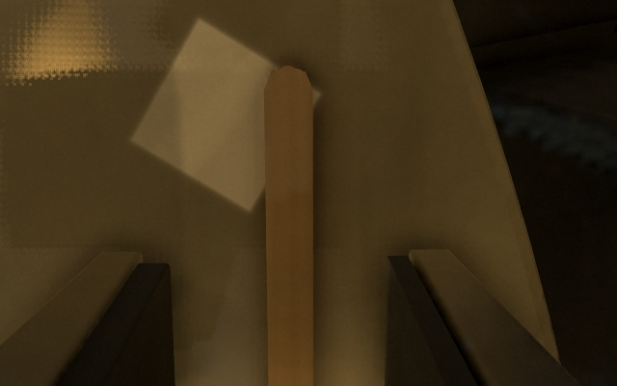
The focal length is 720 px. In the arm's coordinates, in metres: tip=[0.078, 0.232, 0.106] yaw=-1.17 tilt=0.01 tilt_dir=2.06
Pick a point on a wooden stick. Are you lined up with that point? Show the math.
Wooden stick: at (292, 275)
Going straight down, the gripper lands at: (280, 314)
Error right in the image ≈ 0.001 m
Error up in the image ≈ 0.005 m
Image right, in the arm's axes = (cos(yaw), sin(yaw)) = (cos(-1.17), sin(-1.17)) = (0.390, -0.921)
Image up, in the arm's axes = (-sin(yaw), cos(yaw)) = (0.921, 0.390)
Move = error right * image right + error up * image up = 0.001 * (0.390, -0.921) + 0.005 * (0.921, 0.390) = (0.005, 0.001) m
Goal = tip + move = (0.078, 0.232) + (0.005, 0.001) = (0.083, 0.233) m
Length of the move = sqrt(0.005^2 + 0.001^2) = 0.005 m
Lined up (within 0.02 m)? 0.005 < 0.02, so yes
